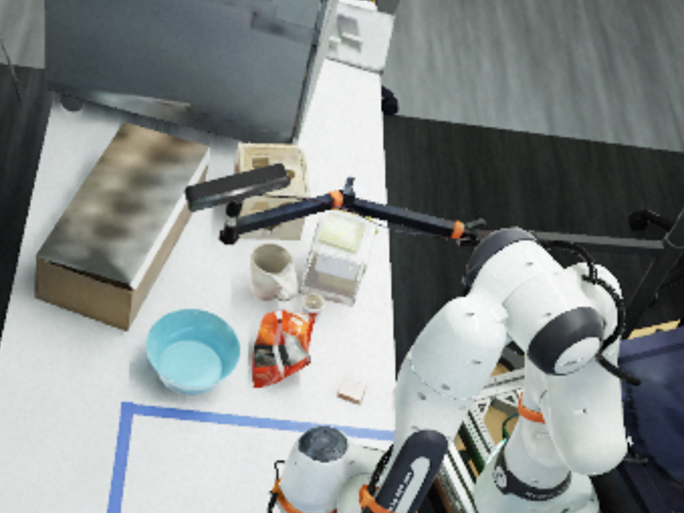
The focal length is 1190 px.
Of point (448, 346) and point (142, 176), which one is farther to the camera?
point (142, 176)

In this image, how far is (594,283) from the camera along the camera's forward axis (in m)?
1.580

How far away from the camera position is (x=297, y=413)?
223.7 cm

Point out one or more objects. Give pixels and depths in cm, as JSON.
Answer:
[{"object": "long cardboard box", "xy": [142, 196], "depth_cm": 232.3}, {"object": "plastic box", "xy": [323, 277], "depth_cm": 238.6}, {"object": "blue bowl", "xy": [176, 352], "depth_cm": 226.8}, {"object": "red snack bag", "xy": [275, 356], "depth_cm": 224.8}]

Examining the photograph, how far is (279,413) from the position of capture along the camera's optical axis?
2229 mm

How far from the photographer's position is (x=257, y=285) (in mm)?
2347

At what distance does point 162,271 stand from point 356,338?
412 millimetres

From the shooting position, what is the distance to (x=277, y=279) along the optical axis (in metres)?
2.307

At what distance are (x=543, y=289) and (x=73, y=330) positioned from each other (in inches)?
42.09

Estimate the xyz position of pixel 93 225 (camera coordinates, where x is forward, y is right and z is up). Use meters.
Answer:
(2.258, -0.474, 0.060)

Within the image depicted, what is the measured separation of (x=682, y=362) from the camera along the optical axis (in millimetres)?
2180

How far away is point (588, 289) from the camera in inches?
62.90

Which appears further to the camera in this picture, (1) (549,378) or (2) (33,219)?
(2) (33,219)

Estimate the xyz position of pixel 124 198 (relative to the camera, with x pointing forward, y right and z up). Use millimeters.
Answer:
(2313, -426, 112)

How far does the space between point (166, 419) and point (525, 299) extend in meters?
0.887

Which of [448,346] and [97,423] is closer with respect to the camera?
[448,346]

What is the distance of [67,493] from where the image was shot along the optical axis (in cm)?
204.2

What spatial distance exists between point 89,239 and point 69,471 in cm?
43.9
